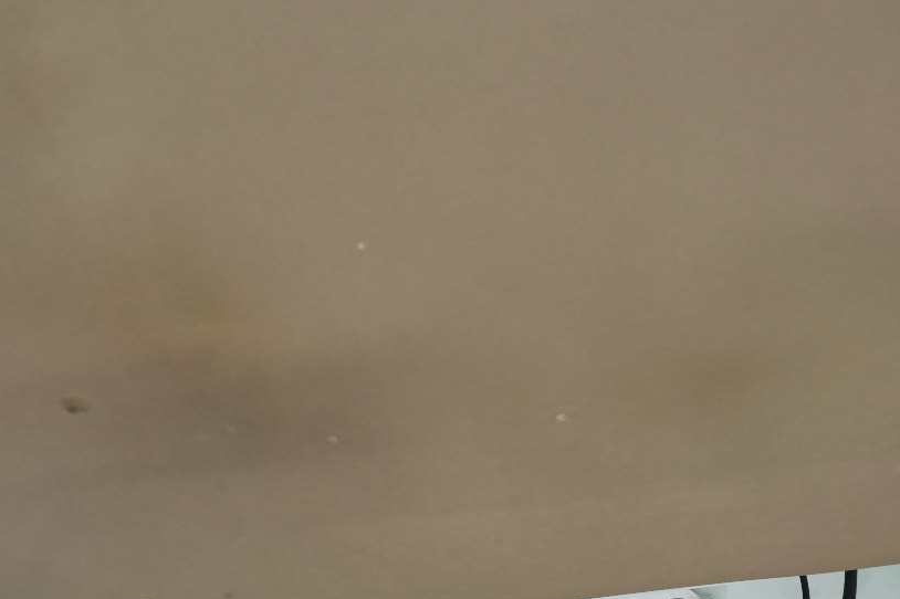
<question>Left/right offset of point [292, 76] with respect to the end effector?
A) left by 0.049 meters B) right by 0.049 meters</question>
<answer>A)</answer>
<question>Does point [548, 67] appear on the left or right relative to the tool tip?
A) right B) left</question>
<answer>A)</answer>
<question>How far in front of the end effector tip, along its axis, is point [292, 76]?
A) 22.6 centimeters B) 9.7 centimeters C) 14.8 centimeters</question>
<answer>A)</answer>
